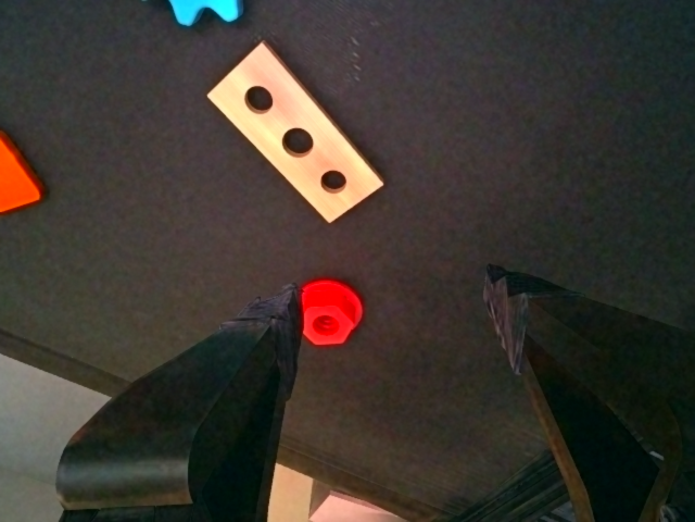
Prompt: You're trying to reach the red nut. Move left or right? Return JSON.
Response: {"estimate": "left"}

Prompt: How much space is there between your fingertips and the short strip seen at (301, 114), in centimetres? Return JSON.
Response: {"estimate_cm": 8.3}

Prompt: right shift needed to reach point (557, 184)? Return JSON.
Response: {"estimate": true}

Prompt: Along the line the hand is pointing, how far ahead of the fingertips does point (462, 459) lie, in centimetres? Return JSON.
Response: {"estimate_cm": 7.3}

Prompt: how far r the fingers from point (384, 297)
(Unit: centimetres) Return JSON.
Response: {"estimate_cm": 10.1}

